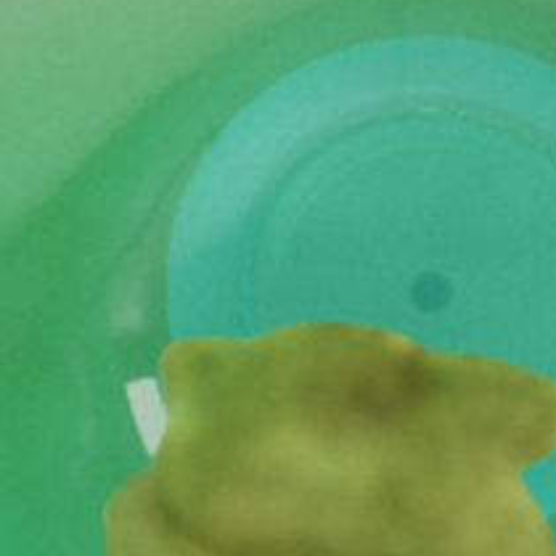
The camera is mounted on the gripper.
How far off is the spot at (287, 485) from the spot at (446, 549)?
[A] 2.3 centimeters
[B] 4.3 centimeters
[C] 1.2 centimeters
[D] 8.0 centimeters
[A] 2.3 centimeters
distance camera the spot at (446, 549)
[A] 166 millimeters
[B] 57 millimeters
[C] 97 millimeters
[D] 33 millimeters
[A] 166 millimeters
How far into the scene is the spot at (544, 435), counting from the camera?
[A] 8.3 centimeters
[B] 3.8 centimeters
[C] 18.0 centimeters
[C] 18.0 centimeters
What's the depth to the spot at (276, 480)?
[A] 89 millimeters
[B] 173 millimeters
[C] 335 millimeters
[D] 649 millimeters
[B] 173 millimeters
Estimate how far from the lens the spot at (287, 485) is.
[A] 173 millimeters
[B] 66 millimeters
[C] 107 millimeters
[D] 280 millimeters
[A] 173 millimeters
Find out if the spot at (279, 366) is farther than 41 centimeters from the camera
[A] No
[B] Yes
[A] No
